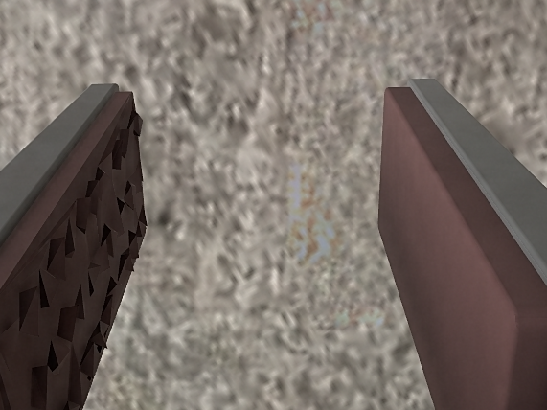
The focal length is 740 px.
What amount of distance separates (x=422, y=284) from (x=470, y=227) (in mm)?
16

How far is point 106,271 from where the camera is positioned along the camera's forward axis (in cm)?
7.6

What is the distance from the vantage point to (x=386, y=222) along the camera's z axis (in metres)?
0.09

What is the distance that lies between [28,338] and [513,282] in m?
0.03

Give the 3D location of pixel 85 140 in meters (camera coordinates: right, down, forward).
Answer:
(-0.019, -0.006, 0.074)

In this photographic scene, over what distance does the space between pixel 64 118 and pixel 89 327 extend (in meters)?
0.02

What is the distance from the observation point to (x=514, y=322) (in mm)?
43

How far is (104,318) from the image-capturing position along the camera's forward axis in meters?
0.07

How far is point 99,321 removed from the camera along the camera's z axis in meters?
0.07

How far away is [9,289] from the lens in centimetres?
4.8

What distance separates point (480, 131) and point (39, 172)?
0.04 metres

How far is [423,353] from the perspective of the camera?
69 mm

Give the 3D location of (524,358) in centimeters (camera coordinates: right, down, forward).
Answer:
(1.5, 0.9, 4.4)

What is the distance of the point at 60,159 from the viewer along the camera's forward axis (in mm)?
68

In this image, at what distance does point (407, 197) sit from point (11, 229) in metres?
0.04

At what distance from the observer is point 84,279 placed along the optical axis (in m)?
0.07

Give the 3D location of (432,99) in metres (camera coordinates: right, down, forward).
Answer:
(0.018, -0.012, 0.084)
